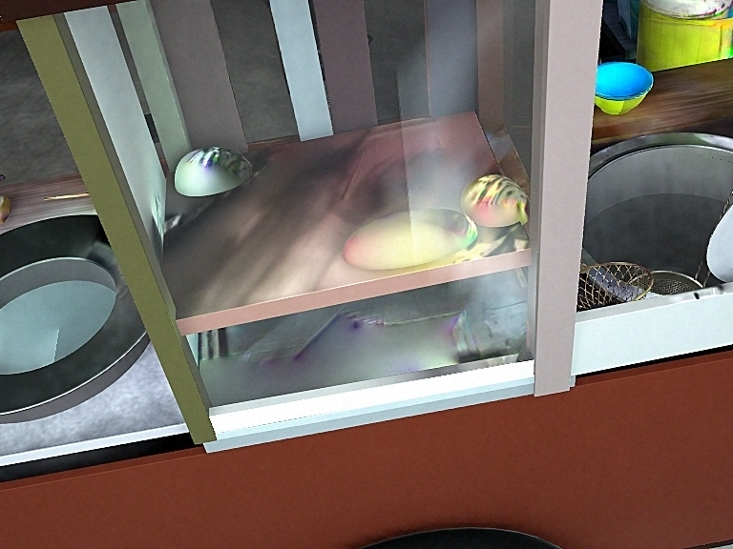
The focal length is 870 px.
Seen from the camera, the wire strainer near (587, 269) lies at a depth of 4.1 ft.
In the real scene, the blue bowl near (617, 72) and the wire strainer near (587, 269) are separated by 1.8 ft, point to point.
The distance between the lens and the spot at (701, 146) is 4.7 ft.
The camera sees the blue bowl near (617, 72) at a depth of 5.3 ft.
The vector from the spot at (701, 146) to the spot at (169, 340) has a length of 3.1 ft.
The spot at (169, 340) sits 3.4 ft from the camera.
